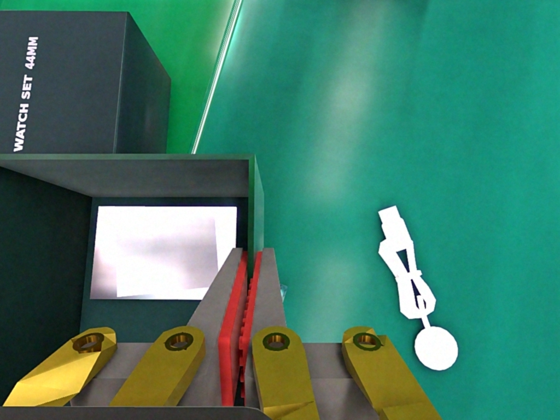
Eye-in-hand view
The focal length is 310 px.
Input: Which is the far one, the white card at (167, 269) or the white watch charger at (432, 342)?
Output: Probably the white watch charger.
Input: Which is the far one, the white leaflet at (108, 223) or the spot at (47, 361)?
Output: Probably the white leaflet at (108, 223).
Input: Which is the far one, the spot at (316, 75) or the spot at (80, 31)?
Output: Probably the spot at (316, 75).
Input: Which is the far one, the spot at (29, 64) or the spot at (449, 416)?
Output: Probably the spot at (449, 416).
